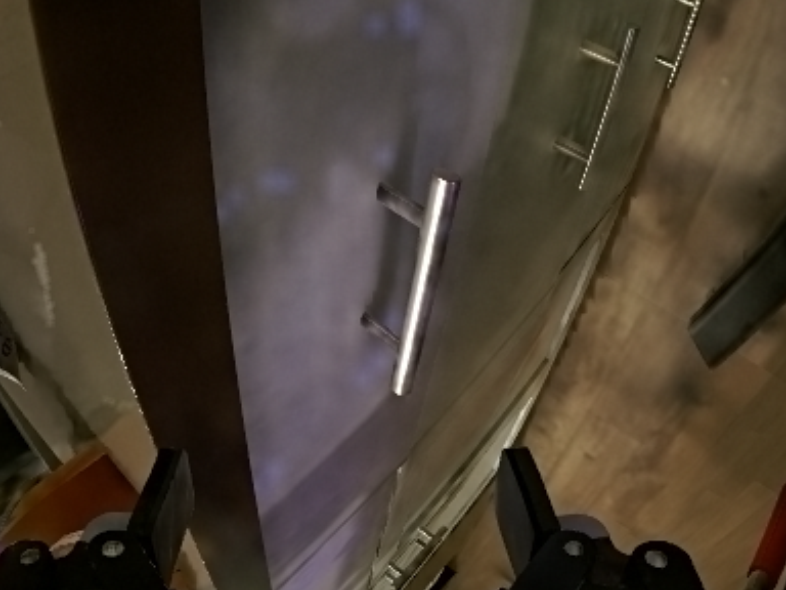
To grasp the spot at pixel 430,13, the jaws have to slide right.
The TCP, moving up or down in the tool frame to center on the spot at pixel 430,13, needs to go 12.5 centimetres up.
Along where the gripper points, the separation between its tips and the spot at pixel 430,13 is 7.6 centimetres.
